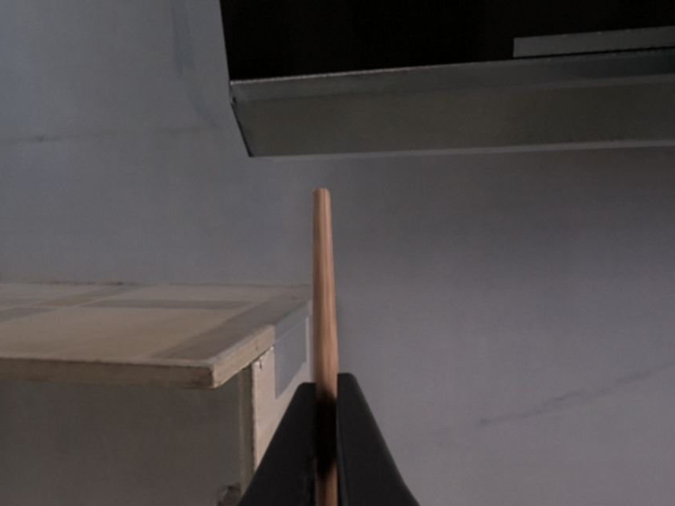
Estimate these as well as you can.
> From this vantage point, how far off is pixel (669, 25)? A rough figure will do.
About 17 cm from the camera.
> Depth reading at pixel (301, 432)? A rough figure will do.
Roughly 8 cm from the viewpoint.
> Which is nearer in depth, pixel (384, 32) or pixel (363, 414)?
It looks like pixel (363, 414) is nearer.
